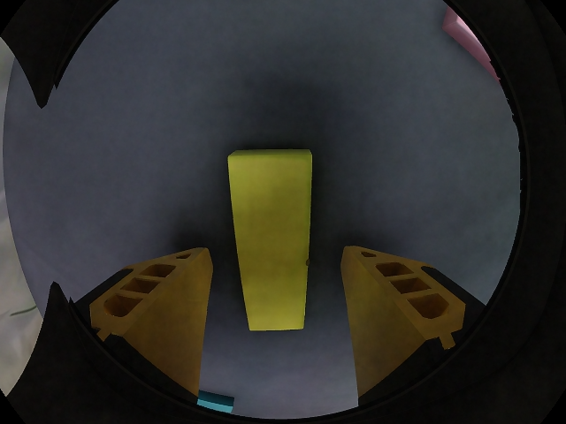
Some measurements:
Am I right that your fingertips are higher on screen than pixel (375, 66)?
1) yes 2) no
2) no
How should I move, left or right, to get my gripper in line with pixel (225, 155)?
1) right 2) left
2) left
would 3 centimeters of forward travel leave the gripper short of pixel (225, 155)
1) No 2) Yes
1) No
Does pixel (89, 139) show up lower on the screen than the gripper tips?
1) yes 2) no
2) no
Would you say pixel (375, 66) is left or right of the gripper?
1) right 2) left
1) right
